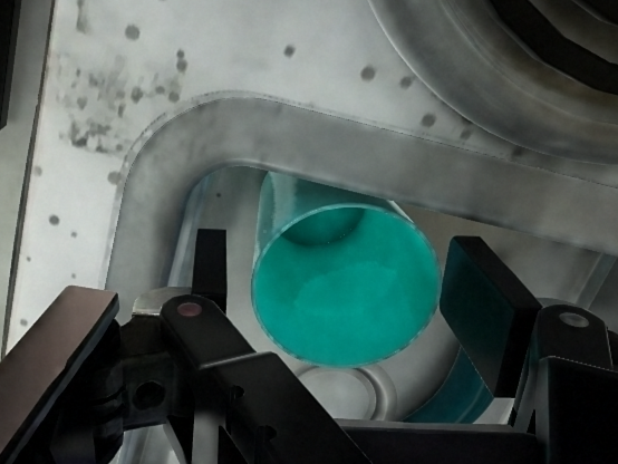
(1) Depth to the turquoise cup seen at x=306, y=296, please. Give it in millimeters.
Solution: 206 mm
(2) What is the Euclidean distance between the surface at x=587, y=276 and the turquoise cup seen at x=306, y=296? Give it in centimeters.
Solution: 11.1 cm
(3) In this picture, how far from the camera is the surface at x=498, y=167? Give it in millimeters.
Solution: 158 mm
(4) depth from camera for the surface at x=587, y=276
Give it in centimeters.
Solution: 25.4 cm
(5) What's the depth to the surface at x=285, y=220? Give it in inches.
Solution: 6.4 in
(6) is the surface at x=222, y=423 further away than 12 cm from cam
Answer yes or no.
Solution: no
